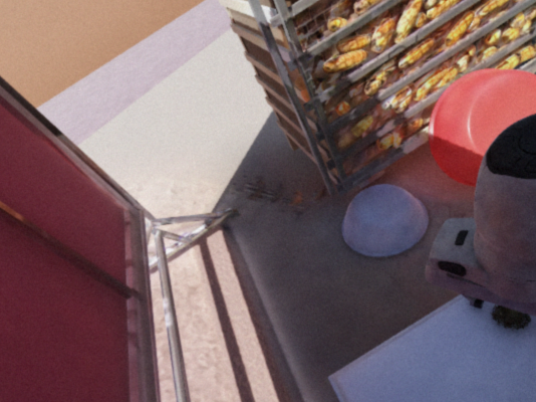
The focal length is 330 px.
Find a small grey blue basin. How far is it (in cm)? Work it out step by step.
Position in the image: (376, 215)
Edges: (351, 201), (415, 244)
Apparent span = √((415 - 351)² + (244 - 201)²) = 77 px
True span ≈ 29.9 cm
Depth = focal length × true span / apparent span = 330 × 29.9 / 77 = 128.1 cm
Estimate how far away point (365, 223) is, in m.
1.245
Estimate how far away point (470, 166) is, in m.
1.143
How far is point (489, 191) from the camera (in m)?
0.259
